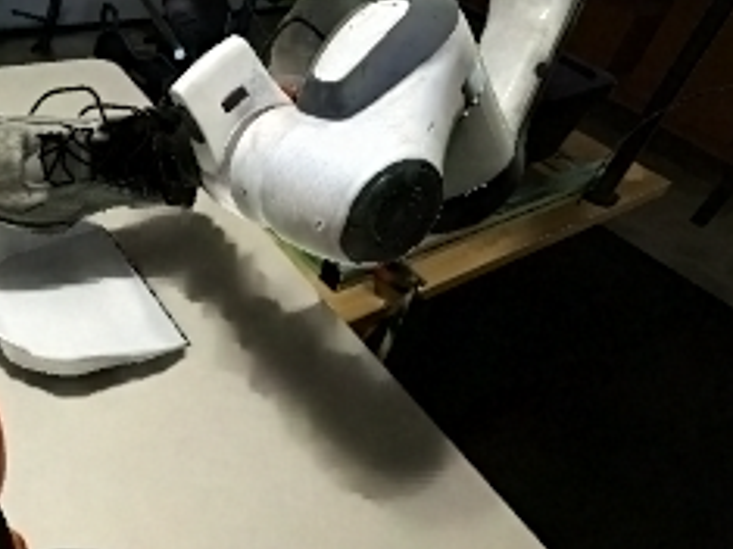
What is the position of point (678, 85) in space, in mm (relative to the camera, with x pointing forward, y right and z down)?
(1275, 463, -285)

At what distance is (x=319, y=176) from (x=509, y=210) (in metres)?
0.853

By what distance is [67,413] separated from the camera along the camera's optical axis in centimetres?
51.8

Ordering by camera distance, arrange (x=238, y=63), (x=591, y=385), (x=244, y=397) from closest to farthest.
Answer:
(x=238, y=63)
(x=244, y=397)
(x=591, y=385)

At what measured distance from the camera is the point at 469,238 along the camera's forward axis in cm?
118.1

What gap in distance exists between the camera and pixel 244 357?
64.0cm

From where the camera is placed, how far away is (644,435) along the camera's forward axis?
2.036 metres

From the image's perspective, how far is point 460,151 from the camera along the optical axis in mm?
477

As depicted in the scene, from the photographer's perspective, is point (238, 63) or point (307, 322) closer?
point (238, 63)

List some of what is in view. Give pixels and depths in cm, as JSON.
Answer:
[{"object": "white dustpan", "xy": [73, 319], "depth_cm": 60.5}]

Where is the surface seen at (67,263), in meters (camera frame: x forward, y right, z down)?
(0.670, -0.344, -0.015)

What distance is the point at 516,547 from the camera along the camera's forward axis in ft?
1.834

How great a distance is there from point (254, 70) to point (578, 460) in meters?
1.677

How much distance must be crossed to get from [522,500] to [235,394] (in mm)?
1308

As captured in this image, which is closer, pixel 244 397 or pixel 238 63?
pixel 238 63

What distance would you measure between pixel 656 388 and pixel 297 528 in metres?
1.939

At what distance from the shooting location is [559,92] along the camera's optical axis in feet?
4.096

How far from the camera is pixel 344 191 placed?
15.47 inches
